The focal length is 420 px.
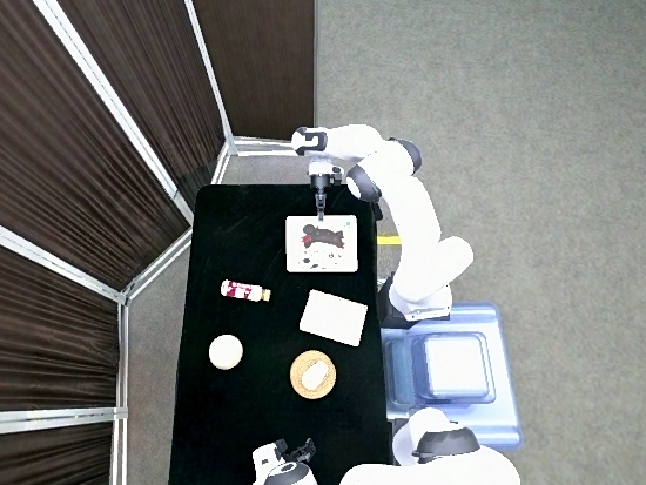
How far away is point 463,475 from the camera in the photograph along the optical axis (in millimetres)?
729

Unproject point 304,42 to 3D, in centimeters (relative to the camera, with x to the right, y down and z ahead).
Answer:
(-7.9, -85.2, 175.6)

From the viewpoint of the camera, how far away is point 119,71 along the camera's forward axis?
1.287 meters

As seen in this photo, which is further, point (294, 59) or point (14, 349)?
point (294, 59)

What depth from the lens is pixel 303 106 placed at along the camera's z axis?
214.7cm

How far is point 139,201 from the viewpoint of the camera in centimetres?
175.3

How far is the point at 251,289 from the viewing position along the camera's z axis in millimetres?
1500

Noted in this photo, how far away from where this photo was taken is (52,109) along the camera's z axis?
3.805 ft

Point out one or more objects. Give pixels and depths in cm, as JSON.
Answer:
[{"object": "coaster", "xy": [295, 375], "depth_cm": 144.5}, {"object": "beige notebook", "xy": [331, 315], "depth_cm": 152.1}]

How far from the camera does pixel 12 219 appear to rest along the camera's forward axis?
129.6 centimetres

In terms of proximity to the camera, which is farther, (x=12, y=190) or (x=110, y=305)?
(x=110, y=305)

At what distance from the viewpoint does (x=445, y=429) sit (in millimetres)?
776

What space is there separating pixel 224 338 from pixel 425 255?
74.8 cm

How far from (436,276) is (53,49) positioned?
1194 millimetres

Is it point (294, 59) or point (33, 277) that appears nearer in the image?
point (33, 277)

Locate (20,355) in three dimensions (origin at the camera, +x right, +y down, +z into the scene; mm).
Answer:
(-994, 370, 1333)

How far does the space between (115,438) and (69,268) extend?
2.772ft

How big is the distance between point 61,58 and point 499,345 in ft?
6.276
